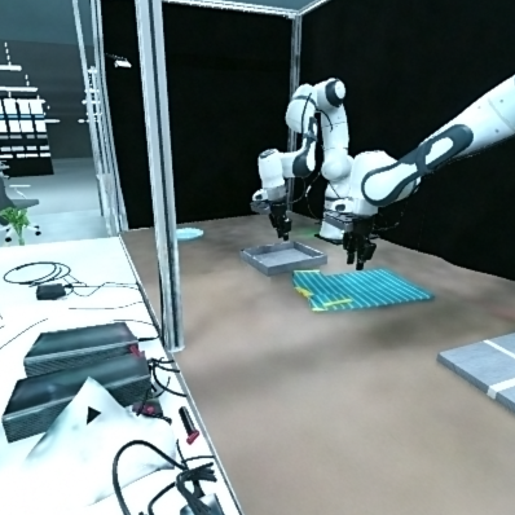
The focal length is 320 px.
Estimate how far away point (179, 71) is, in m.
1.80
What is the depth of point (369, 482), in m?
0.49
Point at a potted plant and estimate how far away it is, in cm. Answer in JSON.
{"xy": [13, 221], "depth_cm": 217.9}
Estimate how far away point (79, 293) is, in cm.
114.9
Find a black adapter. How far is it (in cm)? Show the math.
Pixel: (57, 289)
Opposite edges: (36, 291), (65, 291)
Size in the image = 65 - 36 = 29 px
Real size: about 10.4 cm
Depth = focal length * real size / size in the image = 320 * 10.4 / 29 = 114.8 cm
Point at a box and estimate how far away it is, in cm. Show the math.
Pixel: (289, 251)
Opposite edges: (249, 263), (319, 252)
Size in the image = sqrt((319 - 249)^2 + (263 - 252)^2) = 71 px
Real size: about 30.7 cm
Depth = focal length * real size / size in the image = 320 * 30.7 / 71 = 138.4 cm
